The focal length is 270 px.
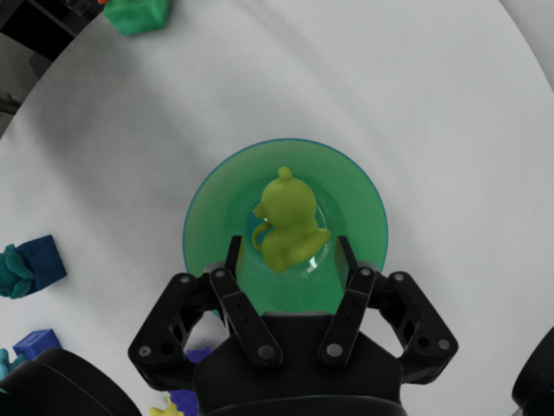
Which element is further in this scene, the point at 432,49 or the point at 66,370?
the point at 432,49

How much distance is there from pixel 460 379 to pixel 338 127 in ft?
1.511

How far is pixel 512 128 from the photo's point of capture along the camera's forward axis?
282mm

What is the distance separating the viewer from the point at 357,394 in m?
0.076

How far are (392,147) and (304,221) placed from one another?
13.4 cm

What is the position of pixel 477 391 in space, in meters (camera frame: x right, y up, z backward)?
(0.393, -0.359, -0.333)

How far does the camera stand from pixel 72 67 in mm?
227

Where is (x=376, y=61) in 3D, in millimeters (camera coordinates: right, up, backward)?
(113, 164, -257)

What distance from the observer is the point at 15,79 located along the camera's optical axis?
82.5 centimetres

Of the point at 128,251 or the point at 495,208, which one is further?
the point at 495,208

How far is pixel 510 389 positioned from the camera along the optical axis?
1.157 ft

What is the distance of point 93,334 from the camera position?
0.262 m

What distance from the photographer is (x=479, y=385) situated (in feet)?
1.087

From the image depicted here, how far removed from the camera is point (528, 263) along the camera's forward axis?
30.9 cm

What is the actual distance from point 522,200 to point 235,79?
443mm

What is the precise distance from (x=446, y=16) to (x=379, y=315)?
1.361 feet

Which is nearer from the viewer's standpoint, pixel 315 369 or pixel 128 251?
pixel 315 369

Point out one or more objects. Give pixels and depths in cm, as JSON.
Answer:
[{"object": "dark blue cube", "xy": [48, 271], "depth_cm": 21.9}, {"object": "yellow animal figurine", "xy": [288, 240], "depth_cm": 23.6}]
